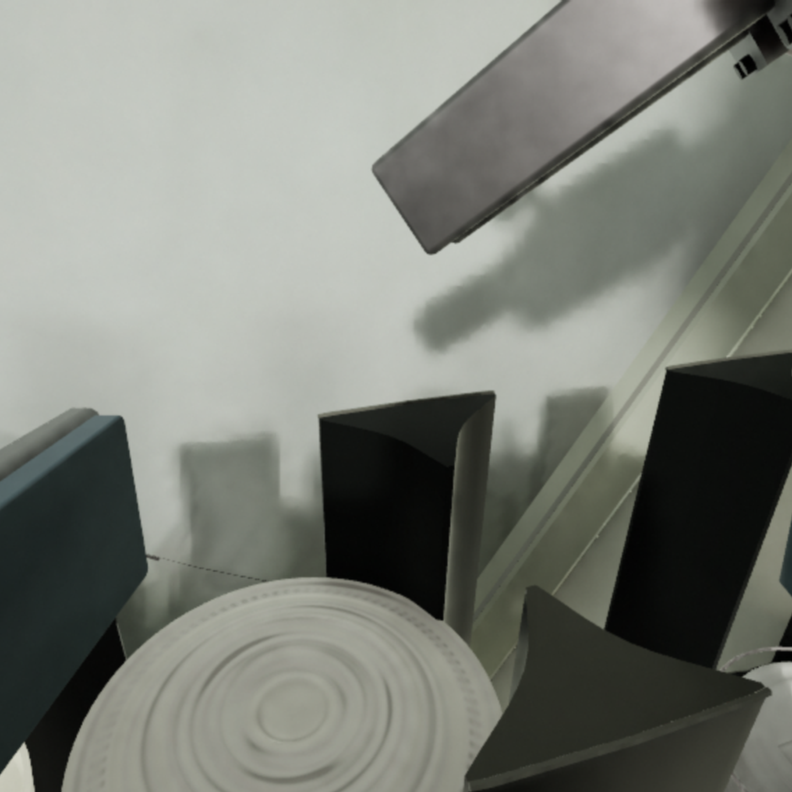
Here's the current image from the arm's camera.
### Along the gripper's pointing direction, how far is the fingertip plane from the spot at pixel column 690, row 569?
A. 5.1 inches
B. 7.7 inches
A

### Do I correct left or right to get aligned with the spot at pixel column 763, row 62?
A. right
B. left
A

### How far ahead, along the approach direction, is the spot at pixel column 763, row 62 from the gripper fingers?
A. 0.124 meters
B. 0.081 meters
B

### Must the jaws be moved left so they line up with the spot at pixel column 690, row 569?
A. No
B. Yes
A

